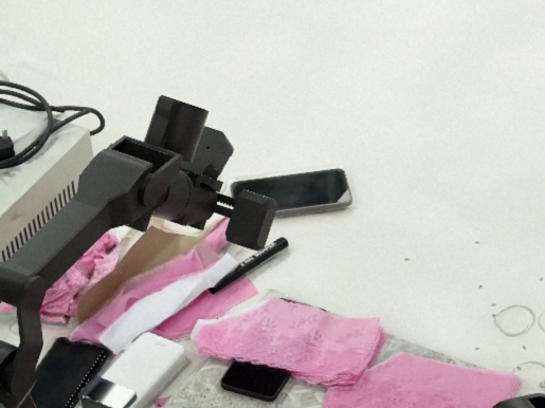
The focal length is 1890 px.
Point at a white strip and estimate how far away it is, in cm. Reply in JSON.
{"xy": [187, 285], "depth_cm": 248.1}
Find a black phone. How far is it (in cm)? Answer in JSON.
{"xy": [266, 377], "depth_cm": 236.7}
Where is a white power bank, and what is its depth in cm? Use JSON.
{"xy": [130, 379], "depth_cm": 235.9}
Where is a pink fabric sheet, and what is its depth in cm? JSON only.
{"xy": [124, 298], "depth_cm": 245.9}
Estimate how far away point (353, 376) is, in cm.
235.4
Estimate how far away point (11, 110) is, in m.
2.631
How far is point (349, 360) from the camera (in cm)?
237.3
